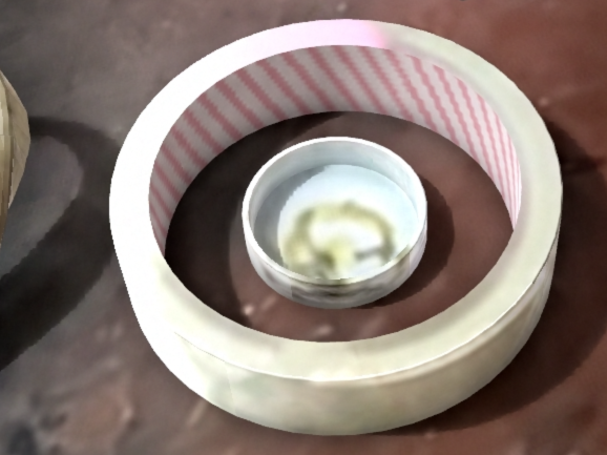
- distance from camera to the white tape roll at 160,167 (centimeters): 30.1
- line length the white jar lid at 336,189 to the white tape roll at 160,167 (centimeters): 4.1
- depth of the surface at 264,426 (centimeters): 28.3
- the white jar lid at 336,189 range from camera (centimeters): 31.6
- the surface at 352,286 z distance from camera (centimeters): 29.2
